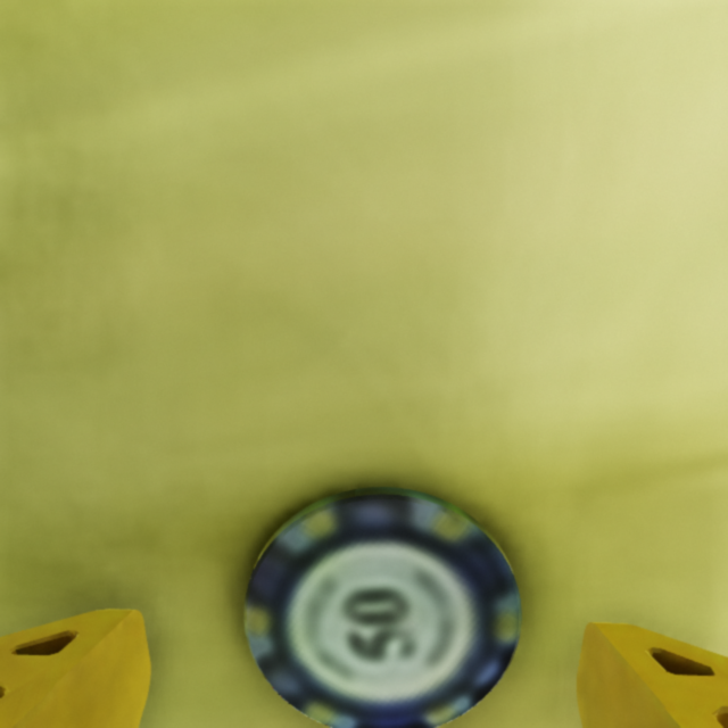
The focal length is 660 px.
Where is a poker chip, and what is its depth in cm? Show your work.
Location: (391, 572)
Endpoints: (244, 607), (520, 607)
Apparent size = 520 − 244 = 276 px
Physical size ≈ 3.9 cm
Depth = focal length × physical size ÷ apparent size = 660 × 3.9 ÷ 276 = 9.3 cm
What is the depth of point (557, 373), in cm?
8.9
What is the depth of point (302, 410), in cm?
9.0
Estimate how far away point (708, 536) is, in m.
0.094
